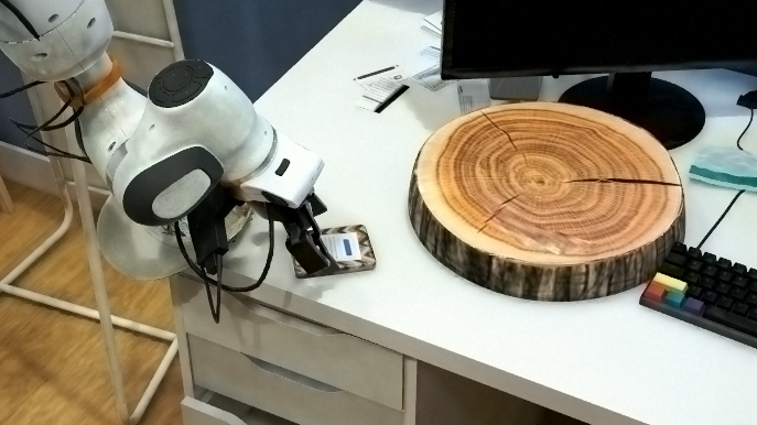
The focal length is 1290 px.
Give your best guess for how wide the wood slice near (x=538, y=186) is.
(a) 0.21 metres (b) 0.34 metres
(b) 0.34 metres
